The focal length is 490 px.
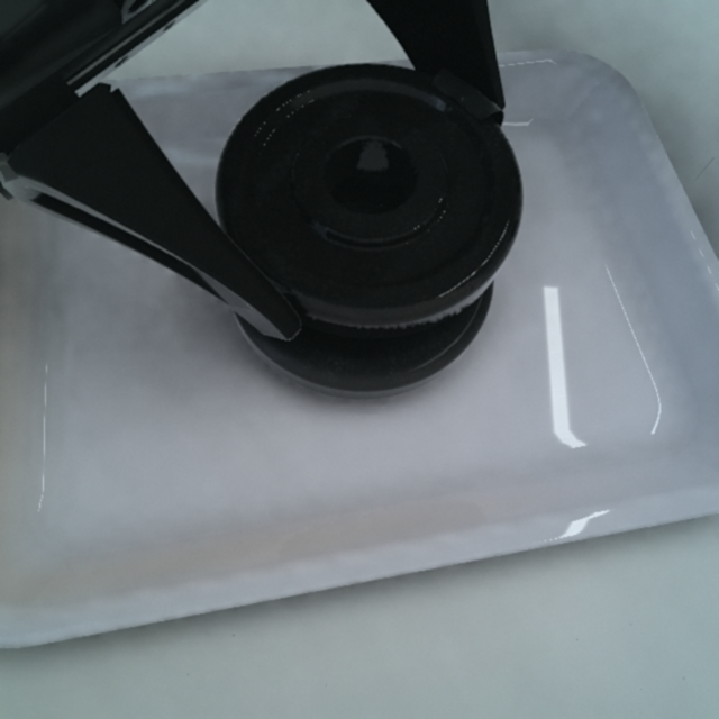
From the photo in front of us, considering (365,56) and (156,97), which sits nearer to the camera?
(156,97)

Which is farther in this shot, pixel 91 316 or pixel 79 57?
pixel 91 316

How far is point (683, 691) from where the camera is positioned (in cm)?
14.8

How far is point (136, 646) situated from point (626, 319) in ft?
0.654

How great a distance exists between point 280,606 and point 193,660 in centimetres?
2.8

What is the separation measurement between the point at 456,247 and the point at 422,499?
0.078m

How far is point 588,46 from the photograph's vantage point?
245mm

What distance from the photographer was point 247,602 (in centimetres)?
13.1

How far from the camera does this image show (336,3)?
0.245m

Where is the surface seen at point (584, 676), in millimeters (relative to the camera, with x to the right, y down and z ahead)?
(68, 95, 148)

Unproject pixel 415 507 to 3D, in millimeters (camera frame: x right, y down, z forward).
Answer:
(17, 46, 152)

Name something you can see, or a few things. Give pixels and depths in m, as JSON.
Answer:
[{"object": "black plate", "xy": [451, 164], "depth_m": 0.153}]

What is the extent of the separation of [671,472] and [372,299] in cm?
11.2

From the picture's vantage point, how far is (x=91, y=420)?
0.533ft

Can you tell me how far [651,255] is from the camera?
189mm

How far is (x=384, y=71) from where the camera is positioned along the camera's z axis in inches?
6.35

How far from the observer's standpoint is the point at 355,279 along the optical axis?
0.457ft

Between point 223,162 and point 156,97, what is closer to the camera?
point 223,162
